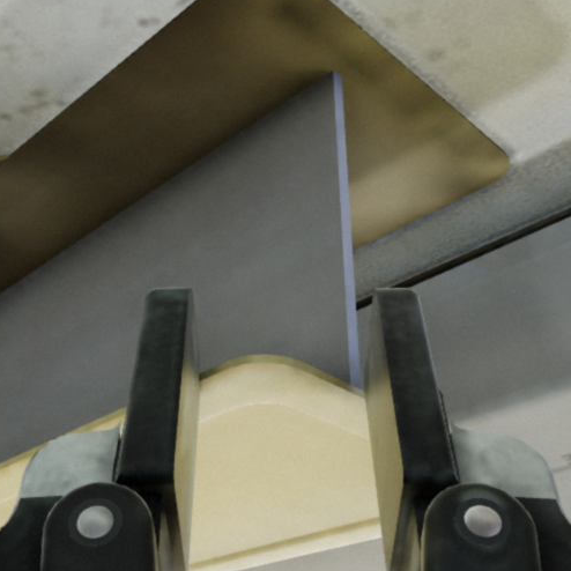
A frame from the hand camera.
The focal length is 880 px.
Which one is more in the foreground, the spot at 317,334 or the spot at 138,79? Use a full sentence. Of the spot at 138,79 and the spot at 317,334, the one nearer the lens is the spot at 317,334.
camera distance: the spot at 101,67 less than the spot at 51,281? Answer yes or no. Yes.
The spot at 356,425 is how far from the camera? Use a full sentence. The spot at 356,425 is at a depth of 0.153 m.
